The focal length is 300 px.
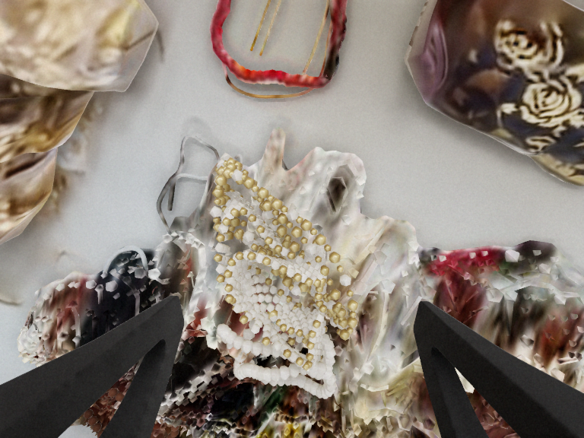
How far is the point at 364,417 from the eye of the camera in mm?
159

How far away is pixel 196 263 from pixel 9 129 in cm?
10.3

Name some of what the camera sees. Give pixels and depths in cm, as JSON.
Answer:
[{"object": "red bead necklace", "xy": [217, 46], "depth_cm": 14.9}]

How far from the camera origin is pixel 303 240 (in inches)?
4.91

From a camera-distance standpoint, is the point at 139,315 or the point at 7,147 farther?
the point at 7,147

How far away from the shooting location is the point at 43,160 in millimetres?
156

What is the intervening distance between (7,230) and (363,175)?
0.19 meters

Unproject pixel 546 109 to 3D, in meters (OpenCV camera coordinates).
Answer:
(0.113, -0.048, 0.133)

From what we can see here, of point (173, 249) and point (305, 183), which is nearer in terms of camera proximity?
point (305, 183)

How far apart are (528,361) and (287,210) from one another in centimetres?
15.1

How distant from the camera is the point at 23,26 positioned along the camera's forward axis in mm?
118

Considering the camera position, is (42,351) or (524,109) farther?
(42,351)

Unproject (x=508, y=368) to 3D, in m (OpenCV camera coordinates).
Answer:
(0.046, 0.032, 0.064)

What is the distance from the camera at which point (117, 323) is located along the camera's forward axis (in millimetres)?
168

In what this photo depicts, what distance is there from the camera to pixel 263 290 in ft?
0.47

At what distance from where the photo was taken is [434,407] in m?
0.09

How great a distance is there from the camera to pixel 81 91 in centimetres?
15.0

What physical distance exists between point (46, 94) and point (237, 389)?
183 mm
